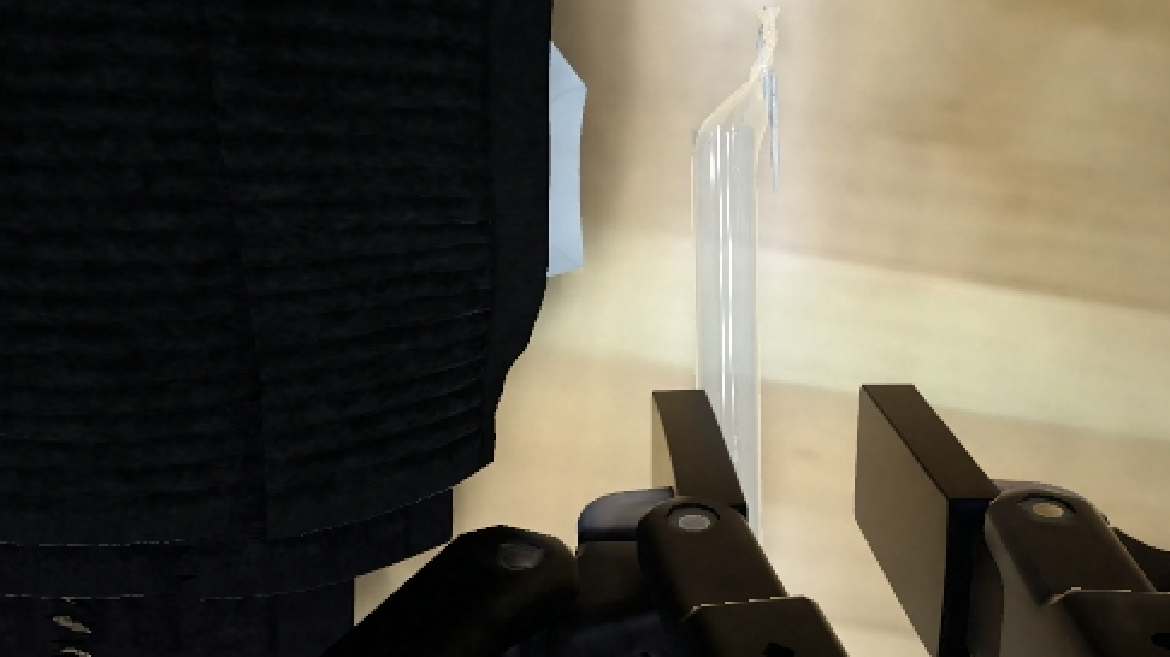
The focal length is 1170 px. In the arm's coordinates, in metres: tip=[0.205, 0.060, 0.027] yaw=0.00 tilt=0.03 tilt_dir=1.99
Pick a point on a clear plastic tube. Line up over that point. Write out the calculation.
Clear plastic tube: at (733, 138)
Going straight down, the gripper lands at: (722, 342)
Error right in the image ≈ 0.001 m
Error up in the image ≈ 0.039 m
Image right, in the arm's axes = (cos(yaw), sin(yaw)) = (cos(0.00), sin(0.00)) = (1.000, 0.000)
Image up, in the arm's axes = (-sin(yaw), cos(yaw)) = (0.000, 1.000)
Move = error right × image right + error up × image up = 0.001 × (1.000, 0.000) + 0.039 × (0.000, 1.000) = (0.001, 0.039) m
New position = tip + move = (0.205, 0.060) + (0.001, 0.039) = (0.206, 0.099) m
Distance to move = √(0.001² + 0.039²) = 0.039 m
Already lined up (within 0.02 m)? 0.039 ≥ 0.02, so no
